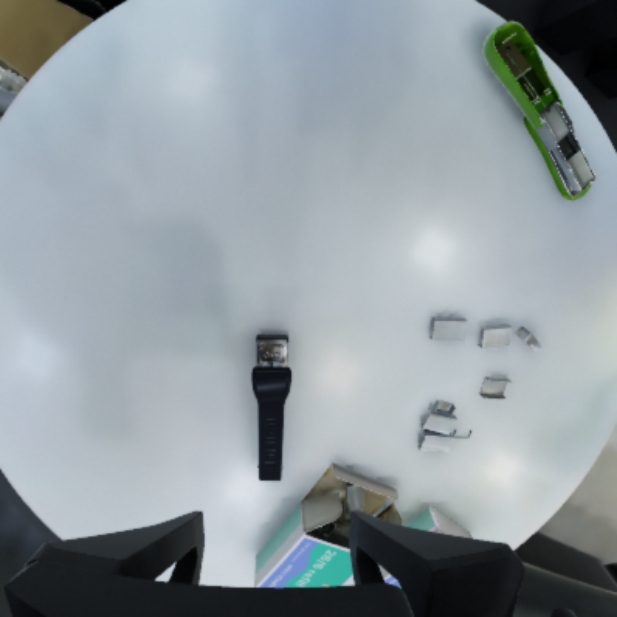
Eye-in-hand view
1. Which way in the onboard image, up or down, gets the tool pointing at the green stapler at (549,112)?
Up.
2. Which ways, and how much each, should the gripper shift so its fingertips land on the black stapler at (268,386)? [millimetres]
Left: 4 millimeters, up: 31 millimeters and forward: 81 millimeters.
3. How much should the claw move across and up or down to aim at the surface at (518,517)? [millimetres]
Right: 189 millimeters and down: 108 millimeters.
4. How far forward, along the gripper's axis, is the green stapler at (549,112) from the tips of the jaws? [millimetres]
73 millimeters.
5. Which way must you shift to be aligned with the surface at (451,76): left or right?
Right.
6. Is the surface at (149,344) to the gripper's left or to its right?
Left.
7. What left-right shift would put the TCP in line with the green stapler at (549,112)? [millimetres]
Right: 151 millimeters.
